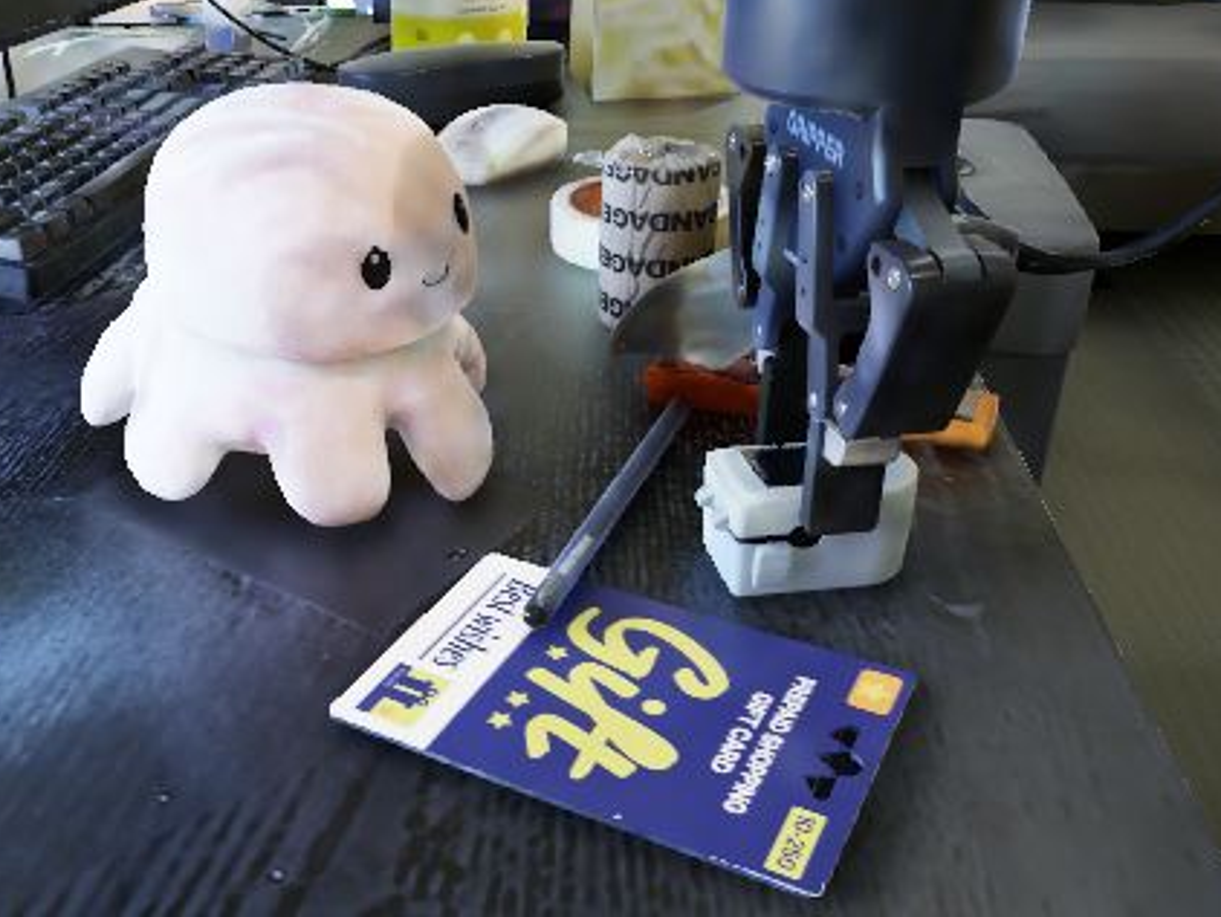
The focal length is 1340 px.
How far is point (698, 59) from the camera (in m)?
0.959
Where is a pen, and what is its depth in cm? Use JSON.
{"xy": [600, 513], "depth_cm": 43.3}
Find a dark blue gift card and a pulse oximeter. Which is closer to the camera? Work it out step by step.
Dark blue gift card: at (658, 727), depth ≈ 34.9 cm
Pulse oximeter: at (768, 504), depth ≈ 38.9 cm
Comparison: 34.9 < 38.9
Answer: dark blue gift card
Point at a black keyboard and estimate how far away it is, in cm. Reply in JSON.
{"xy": [94, 143], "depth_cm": 78.0}
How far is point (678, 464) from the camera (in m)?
0.482
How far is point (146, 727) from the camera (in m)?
0.362
